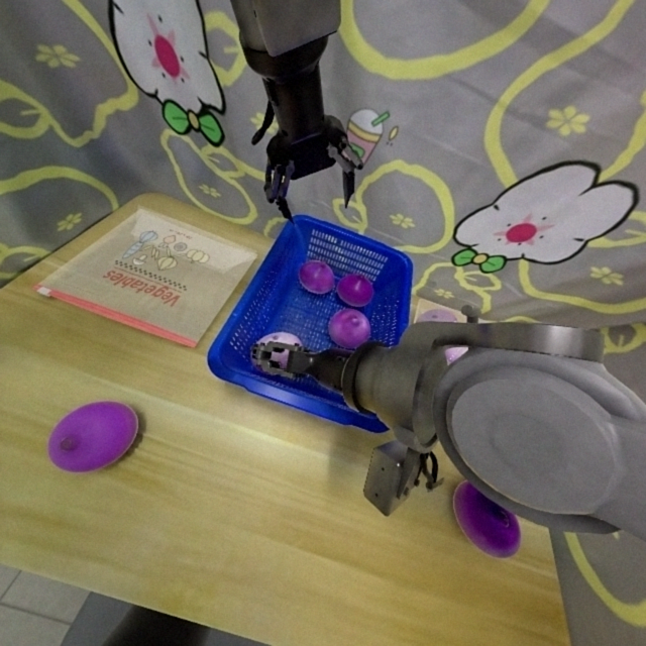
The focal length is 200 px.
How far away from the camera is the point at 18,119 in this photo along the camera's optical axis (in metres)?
0.281

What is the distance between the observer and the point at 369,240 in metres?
0.418

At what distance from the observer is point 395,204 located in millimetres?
374

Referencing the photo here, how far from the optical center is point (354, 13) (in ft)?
0.728

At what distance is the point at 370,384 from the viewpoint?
6.68 inches

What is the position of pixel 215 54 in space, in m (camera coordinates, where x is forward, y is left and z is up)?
(0.250, 0.132, 0.330)

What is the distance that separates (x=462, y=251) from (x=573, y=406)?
415 mm

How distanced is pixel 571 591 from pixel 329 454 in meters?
0.418

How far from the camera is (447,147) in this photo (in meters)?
0.295

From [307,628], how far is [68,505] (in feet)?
1.054

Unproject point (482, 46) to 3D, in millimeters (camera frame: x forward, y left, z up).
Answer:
(222, -175, 302)

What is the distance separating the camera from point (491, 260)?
41.7cm

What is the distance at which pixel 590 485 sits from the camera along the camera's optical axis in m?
0.078

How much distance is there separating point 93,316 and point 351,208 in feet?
1.637

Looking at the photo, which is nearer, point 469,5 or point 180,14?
point 469,5

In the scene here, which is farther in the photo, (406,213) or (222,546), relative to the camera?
(406,213)

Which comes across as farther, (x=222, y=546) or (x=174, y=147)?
(x=174, y=147)
